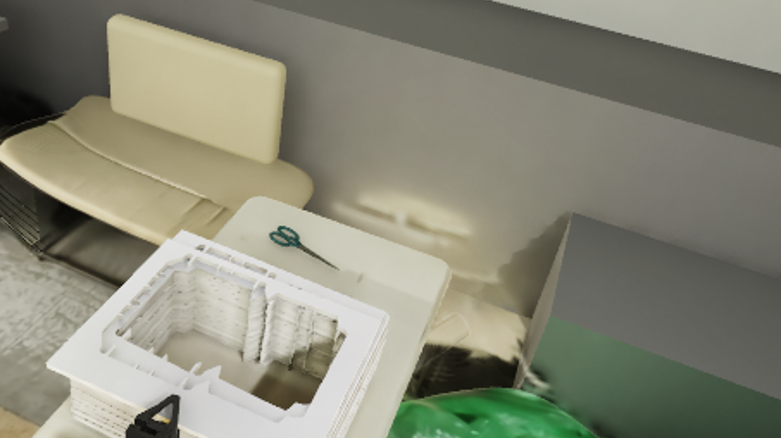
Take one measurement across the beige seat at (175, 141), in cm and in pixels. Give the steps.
Actual span ≈ 98.3 cm
Edges: (69, 109), (313, 183)
Apparent span = √((313 − 69)² + (183 − 109)²) = 255 px
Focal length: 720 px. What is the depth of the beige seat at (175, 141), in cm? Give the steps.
Distance = focal length × actual span ÷ apparent span = 720 × 98.3 ÷ 255 = 277.6 cm
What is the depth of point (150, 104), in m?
2.657
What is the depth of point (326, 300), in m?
1.381
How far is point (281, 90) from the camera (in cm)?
244.3
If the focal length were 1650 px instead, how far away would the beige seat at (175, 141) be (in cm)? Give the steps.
Distance = focal length × actual span ÷ apparent span = 1650 × 98.3 ÷ 255 = 636.1 cm
